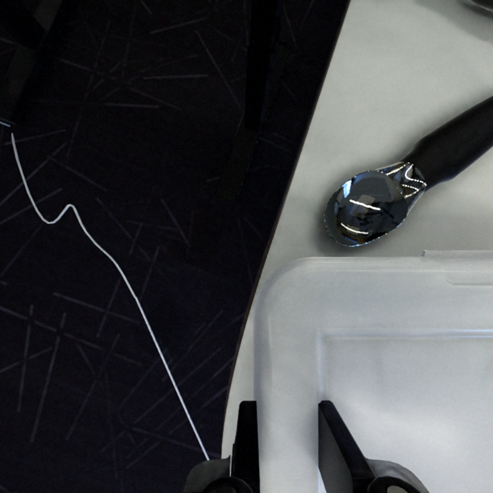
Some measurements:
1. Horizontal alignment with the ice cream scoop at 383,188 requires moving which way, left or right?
right
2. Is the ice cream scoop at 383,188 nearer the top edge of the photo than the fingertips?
Yes.
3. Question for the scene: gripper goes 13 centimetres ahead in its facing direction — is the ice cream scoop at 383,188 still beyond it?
No.
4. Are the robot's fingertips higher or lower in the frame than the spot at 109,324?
Lower.
